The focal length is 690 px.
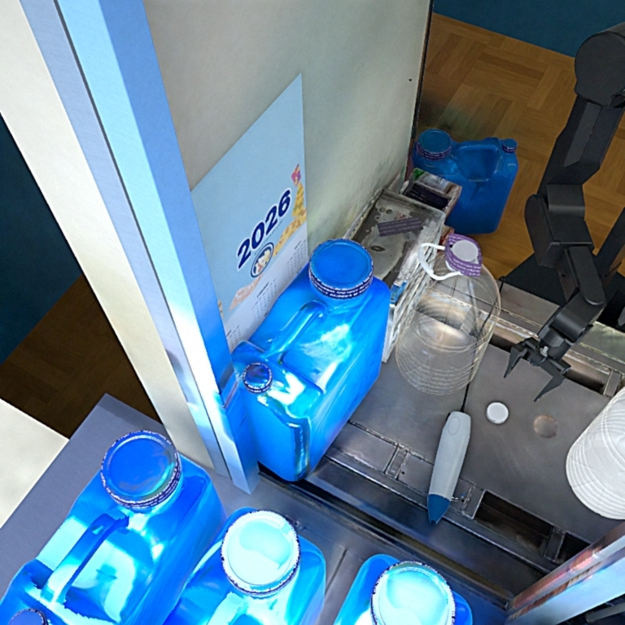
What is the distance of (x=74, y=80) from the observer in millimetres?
574

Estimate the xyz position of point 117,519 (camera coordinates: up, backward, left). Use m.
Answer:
(-0.310, -1.034, 0.292)

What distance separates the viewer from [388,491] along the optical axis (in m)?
1.445

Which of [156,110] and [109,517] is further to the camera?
[109,517]

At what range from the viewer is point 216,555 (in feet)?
3.410

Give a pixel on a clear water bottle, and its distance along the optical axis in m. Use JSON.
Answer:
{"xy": [470, 304], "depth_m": 1.290}

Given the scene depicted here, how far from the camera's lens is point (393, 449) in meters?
1.500

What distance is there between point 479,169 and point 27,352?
1689mm

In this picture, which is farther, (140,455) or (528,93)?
(528,93)

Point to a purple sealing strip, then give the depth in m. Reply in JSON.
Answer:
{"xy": [387, 227], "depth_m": 1.503}

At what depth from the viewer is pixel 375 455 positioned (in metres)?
1.493

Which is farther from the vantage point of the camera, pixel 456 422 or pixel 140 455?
pixel 456 422

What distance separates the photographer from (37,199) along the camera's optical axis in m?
2.193

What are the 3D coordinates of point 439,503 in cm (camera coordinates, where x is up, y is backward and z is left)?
(-38.3, -138.7, -25.6)

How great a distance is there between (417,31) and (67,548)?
1.097 metres

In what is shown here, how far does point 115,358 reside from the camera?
7.815 ft

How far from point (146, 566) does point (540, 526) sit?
2.724 feet

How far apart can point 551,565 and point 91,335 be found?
66.71 inches

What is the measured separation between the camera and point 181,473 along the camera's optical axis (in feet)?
3.574
